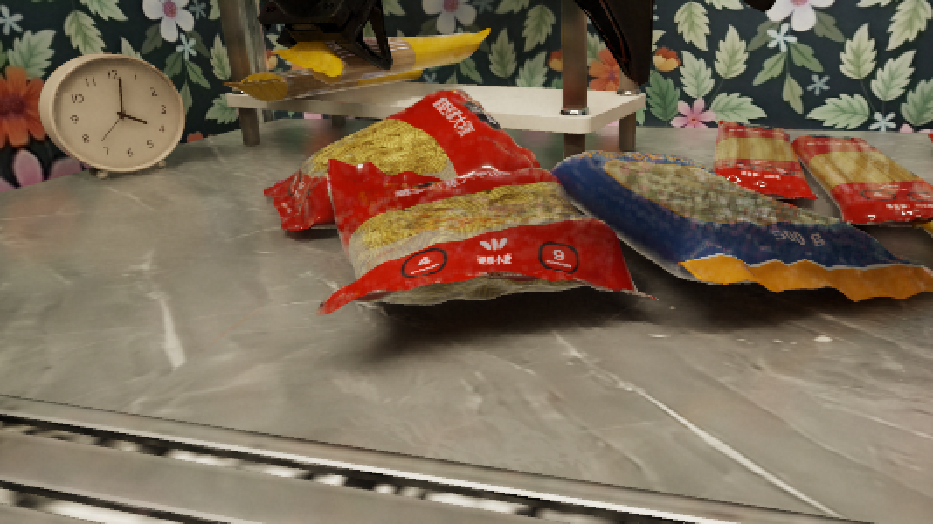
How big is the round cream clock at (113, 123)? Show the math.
Real span: about 12.2 cm
Edge pixels: (101, 54), (123, 172)
Span in the image = sqrt((123 - 101)^2 + (172 - 54)^2) = 120 px
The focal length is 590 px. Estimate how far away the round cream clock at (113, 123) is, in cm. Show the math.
Distance from the camera = focal length * real span / span in the image = 590 * 12.2 / 120 = 60.0 cm
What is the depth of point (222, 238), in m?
0.45
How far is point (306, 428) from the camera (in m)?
0.24
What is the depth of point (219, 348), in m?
0.30
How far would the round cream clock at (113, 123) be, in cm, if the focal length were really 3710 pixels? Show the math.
Distance from the camera = focal length * real span / span in the image = 3710 * 12.2 / 120 = 377.2 cm
